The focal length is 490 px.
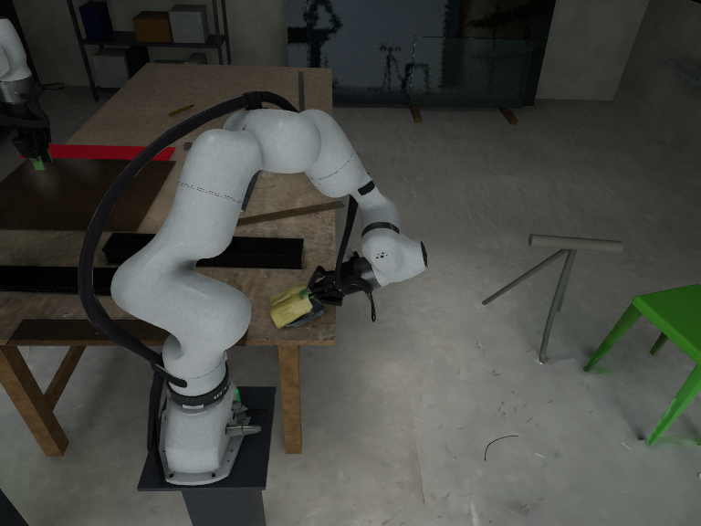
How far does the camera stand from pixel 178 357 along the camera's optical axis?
33.75 inches

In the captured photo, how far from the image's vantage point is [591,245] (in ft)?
6.10

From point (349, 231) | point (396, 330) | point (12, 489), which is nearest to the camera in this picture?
point (349, 231)

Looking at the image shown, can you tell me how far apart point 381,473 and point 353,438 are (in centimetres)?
17.3

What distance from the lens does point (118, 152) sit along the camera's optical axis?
80.97 inches

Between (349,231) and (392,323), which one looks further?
(392,323)

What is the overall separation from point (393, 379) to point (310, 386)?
36.6 centimetres

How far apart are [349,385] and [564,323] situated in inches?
46.12

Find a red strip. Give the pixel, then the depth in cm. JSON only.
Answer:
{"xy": [107, 152], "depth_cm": 204.6}

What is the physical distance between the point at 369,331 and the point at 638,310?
1.15 meters

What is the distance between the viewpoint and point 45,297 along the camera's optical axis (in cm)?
135.1

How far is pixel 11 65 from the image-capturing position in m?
1.09

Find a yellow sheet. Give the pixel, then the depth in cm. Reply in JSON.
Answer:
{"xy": [289, 308], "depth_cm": 129.6}

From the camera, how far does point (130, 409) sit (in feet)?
6.52

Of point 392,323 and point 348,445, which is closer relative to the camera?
point 348,445

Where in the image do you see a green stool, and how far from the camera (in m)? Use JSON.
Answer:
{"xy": [681, 317], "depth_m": 1.857}

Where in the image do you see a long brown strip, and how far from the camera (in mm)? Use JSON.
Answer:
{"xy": [23, 332], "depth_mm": 1238}

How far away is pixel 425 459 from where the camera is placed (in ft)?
6.12

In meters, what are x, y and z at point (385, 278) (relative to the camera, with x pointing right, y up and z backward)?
(0.087, -0.039, -1.207)

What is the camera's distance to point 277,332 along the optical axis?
128.1cm

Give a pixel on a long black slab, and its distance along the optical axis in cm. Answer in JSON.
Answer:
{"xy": [257, 249], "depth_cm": 146.0}

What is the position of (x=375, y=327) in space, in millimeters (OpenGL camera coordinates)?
(123, -317, -2411)
